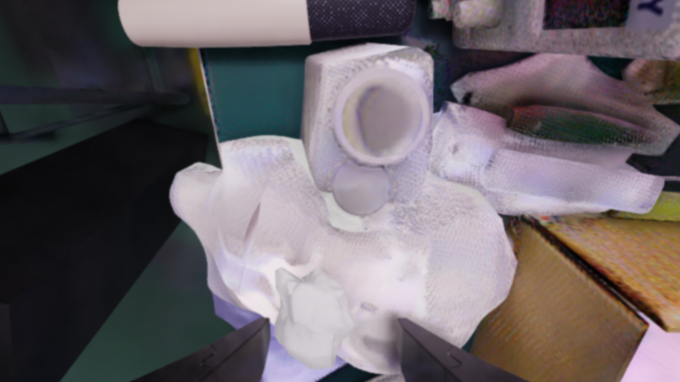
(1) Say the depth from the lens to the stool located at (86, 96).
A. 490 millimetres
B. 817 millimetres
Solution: A. 490 millimetres
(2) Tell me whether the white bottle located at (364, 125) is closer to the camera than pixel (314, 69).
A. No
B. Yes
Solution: B. Yes
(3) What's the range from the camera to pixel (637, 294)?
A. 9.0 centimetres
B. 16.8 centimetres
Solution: B. 16.8 centimetres
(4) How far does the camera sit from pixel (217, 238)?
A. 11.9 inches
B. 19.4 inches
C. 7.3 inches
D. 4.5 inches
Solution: C. 7.3 inches
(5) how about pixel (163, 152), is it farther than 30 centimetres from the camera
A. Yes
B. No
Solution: A. Yes
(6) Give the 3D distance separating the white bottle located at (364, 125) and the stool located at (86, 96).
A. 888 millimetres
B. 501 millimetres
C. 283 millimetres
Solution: B. 501 millimetres
